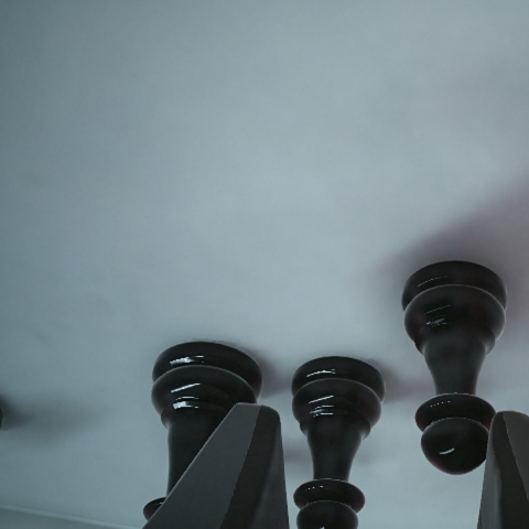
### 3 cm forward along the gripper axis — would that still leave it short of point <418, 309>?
No

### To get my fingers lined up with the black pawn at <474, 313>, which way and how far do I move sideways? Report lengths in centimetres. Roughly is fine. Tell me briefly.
1 cm to the right.

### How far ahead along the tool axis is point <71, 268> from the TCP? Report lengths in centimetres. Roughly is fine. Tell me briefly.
Approximately 2 cm.

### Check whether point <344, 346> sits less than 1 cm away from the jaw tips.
No

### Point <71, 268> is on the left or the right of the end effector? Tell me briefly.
Should be left.

